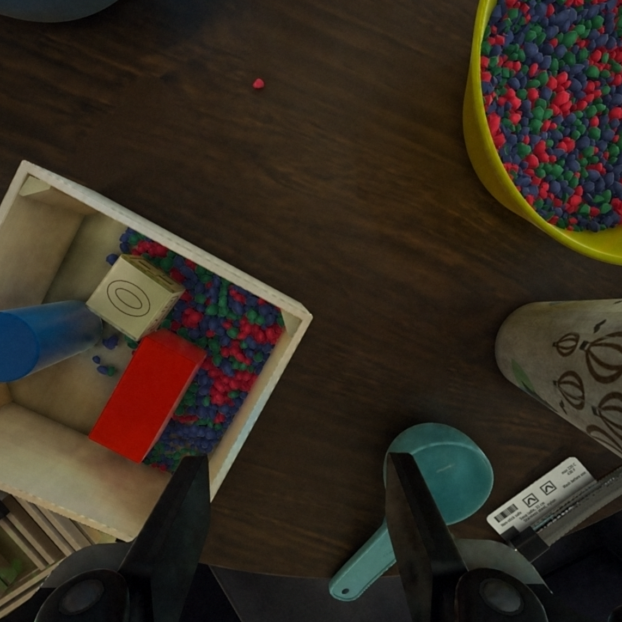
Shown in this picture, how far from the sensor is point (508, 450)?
0.831ft

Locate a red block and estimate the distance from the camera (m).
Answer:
(138, 431), 0.185 m

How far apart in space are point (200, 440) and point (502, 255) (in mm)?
216

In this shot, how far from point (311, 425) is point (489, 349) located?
4.86 inches

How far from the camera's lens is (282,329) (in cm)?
21.9

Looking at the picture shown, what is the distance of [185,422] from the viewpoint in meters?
0.222

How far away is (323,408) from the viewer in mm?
236

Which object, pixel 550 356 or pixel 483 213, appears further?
pixel 483 213

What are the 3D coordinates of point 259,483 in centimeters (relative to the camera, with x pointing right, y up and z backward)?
(-3.3, -10.9, -23.7)

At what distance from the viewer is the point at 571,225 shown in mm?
204

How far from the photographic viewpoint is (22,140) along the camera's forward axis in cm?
20.2

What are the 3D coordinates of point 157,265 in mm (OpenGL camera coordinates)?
(-85, 25, -208)

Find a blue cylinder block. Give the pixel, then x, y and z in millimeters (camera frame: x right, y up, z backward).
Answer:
(29, 341), at (-114, -12, -152)

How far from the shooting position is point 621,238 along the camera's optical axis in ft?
0.648

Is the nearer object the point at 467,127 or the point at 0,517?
the point at 467,127

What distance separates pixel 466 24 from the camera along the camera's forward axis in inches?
8.69

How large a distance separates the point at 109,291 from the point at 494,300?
220mm

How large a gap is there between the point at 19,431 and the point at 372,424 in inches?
7.74
